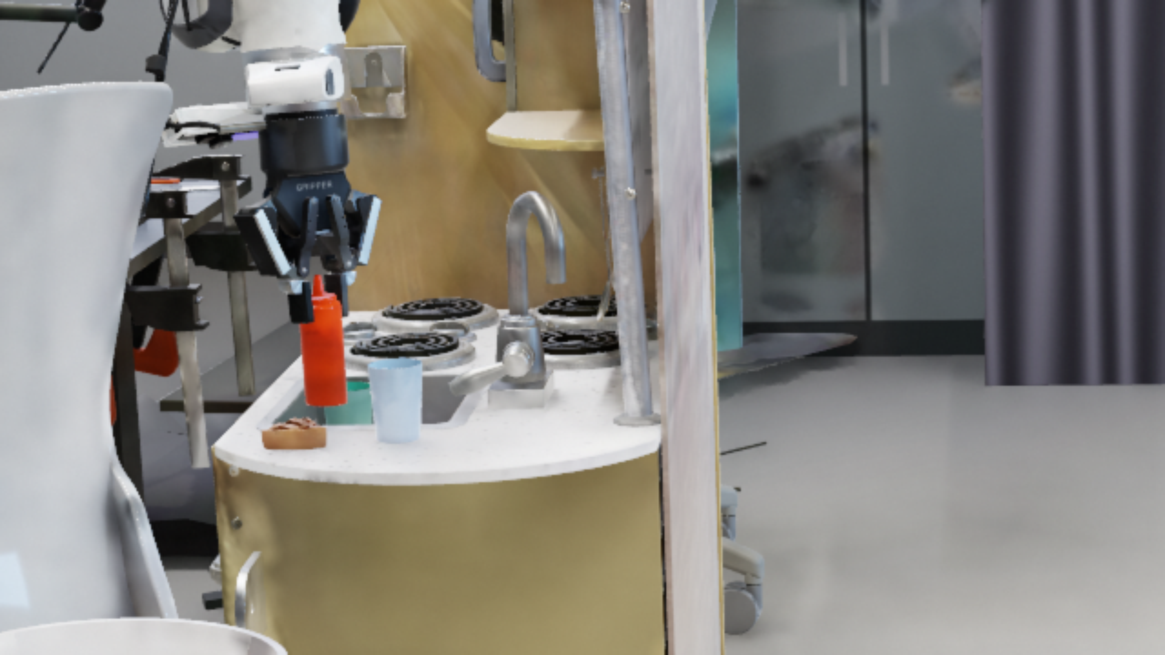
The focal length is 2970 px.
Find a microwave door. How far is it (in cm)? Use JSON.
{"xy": [485, 68], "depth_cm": 285.2}
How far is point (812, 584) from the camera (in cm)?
415.9
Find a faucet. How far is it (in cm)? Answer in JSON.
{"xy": [552, 228], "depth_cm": 260.9}
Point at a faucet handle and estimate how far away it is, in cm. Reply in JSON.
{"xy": [514, 359], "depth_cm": 265.4}
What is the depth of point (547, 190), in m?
3.163
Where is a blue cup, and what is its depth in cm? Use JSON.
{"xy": [399, 377], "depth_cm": 252.8}
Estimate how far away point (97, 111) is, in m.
2.131
